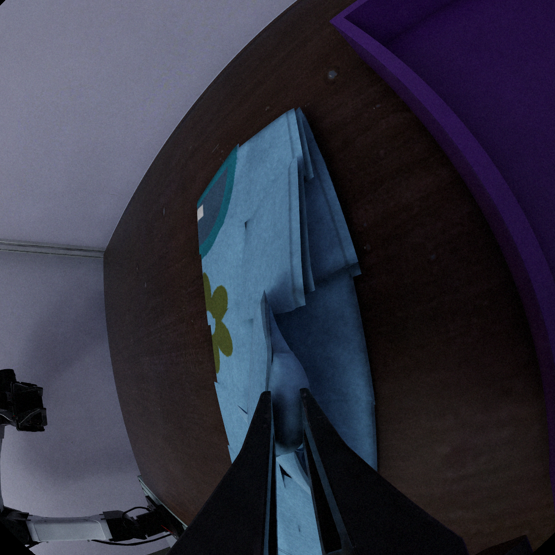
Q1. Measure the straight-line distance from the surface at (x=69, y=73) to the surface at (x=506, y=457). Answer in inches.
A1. ~22.6 in

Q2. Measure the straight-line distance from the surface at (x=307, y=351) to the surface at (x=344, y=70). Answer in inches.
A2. ~8.0 in

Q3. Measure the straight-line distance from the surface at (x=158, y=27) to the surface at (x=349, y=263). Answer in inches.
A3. ~14.4 in

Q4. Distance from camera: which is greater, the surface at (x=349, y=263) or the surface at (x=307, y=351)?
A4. the surface at (x=307, y=351)

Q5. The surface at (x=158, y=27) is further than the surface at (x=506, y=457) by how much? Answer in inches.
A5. ~4.9 in

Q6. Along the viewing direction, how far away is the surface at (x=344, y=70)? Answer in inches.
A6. ~5.8 in

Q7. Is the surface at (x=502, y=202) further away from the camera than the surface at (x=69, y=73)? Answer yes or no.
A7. no

